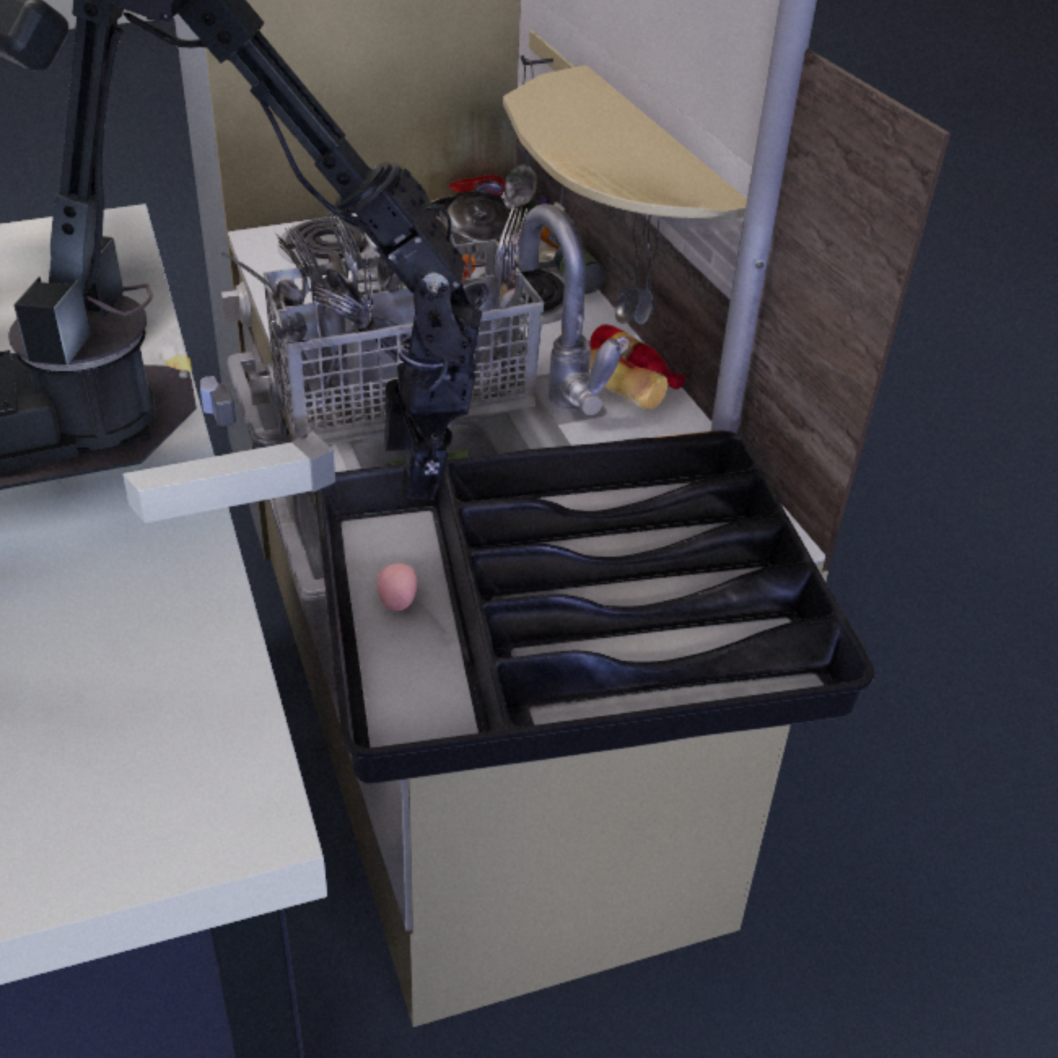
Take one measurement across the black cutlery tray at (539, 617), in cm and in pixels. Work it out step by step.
Actual size ≈ 37.8 cm
Edges: (329, 631), (815, 563)
Apparent size = √((815 − 329)² + (631 − 563)²) = 491 px
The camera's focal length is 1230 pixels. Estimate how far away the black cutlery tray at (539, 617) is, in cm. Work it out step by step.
Distance = focal length × actual size / apparent size = 1230 × 37.8 / 491 = 94.7 cm
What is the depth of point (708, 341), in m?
1.152
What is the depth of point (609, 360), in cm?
112.8
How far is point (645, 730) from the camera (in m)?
0.849
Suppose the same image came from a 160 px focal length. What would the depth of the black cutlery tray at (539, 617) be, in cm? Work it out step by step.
Distance = focal length × actual size / apparent size = 160 × 37.8 / 491 = 12.3 cm
